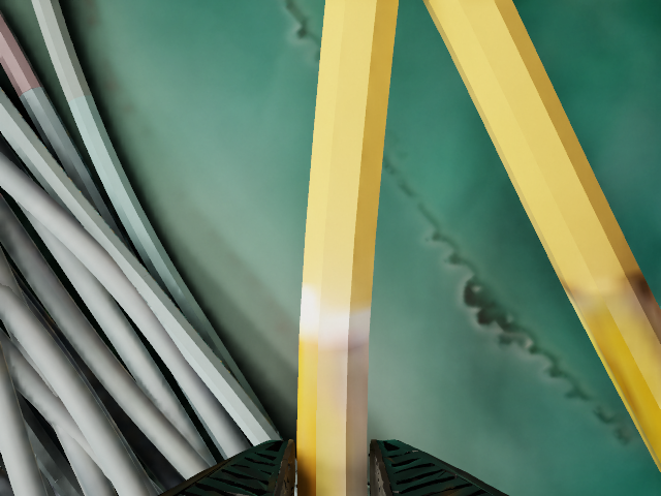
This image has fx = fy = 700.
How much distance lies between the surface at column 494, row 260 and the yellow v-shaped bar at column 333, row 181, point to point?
73 millimetres
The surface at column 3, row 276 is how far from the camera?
170 millimetres
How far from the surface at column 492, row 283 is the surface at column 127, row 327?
95 millimetres
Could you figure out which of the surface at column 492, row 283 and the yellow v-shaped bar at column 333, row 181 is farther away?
The surface at column 492, row 283
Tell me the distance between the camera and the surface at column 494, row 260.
181 millimetres
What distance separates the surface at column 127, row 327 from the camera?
179 millimetres
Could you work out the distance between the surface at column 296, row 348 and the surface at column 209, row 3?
93 millimetres
